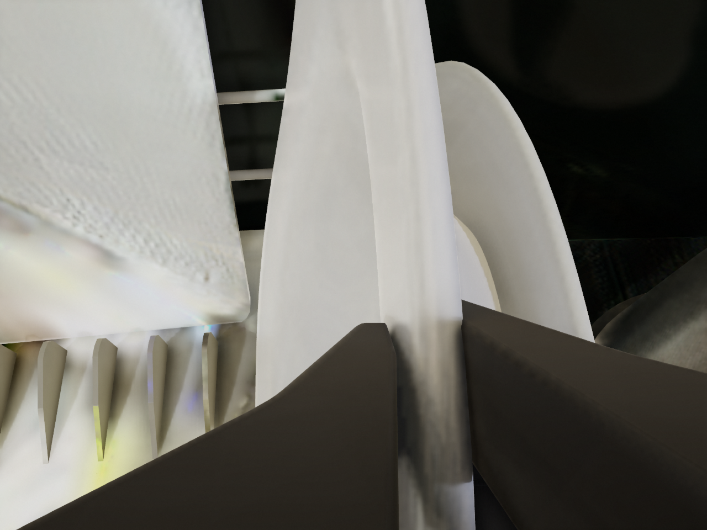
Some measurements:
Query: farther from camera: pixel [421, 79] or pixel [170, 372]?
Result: I'd go with pixel [170, 372].
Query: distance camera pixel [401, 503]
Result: 6.1 centimeters or so.
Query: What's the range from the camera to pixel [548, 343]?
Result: Looks like 4.3 centimeters.
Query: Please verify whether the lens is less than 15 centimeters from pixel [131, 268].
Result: no
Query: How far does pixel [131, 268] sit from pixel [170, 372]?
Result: About 5.5 centimeters apart.
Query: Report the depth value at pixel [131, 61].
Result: Around 26.0 centimeters.
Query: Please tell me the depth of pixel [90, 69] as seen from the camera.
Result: 26.1 centimeters from the camera.
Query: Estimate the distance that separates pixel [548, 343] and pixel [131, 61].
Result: approx 24.8 centimeters
